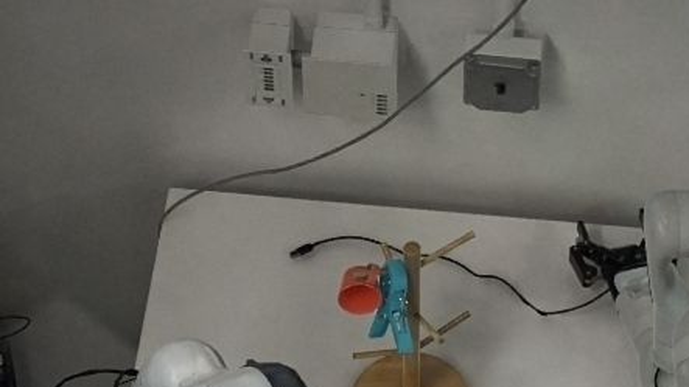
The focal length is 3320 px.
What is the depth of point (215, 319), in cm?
463.8
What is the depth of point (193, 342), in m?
3.749
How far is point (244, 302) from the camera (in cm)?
465.7
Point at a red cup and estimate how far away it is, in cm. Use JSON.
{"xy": [358, 289], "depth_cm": 434.4}
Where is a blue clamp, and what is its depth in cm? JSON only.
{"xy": [405, 338], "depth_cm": 431.2}
